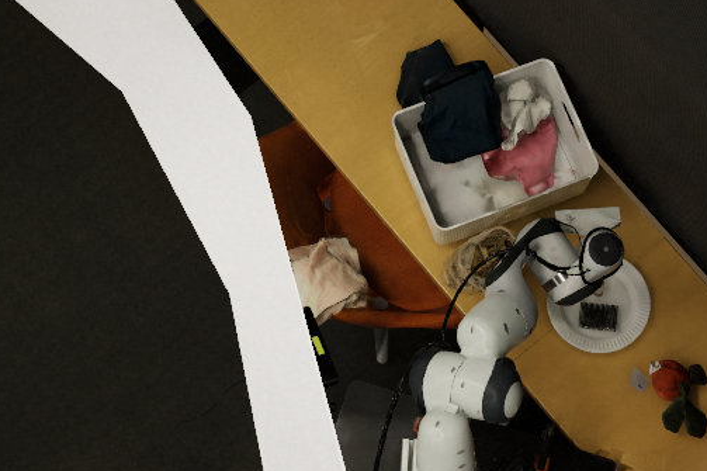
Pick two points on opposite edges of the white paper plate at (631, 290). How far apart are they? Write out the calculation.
Actual size ≈ 22.0 cm
Edges: (559, 333), (649, 291)
Apparent size = √((649 − 559)² + (333 − 291)²) = 99 px
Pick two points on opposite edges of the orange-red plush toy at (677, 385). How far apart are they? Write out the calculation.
Actual size ≈ 14.1 cm
Edges: (677, 362), (679, 428)
Apparent size = √((679 − 677)² + (428 − 362)²) = 66 px
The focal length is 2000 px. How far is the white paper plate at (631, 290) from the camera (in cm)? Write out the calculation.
Distance from the camera = focal length × actual size / apparent size = 2000 × 22.0 / 99 = 444.4 cm
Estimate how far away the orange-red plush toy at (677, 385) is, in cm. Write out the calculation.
Distance from the camera = focal length × actual size / apparent size = 2000 × 14.1 / 66 = 427.3 cm
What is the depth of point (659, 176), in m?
4.340
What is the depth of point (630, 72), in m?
4.080
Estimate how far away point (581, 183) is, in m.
4.337
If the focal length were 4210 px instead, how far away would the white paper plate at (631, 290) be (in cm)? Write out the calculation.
Distance from the camera = focal length × actual size / apparent size = 4210 × 22.0 / 99 = 935.6 cm
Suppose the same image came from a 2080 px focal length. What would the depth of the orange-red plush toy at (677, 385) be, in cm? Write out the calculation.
Distance from the camera = focal length × actual size / apparent size = 2080 × 14.1 / 66 = 444.4 cm
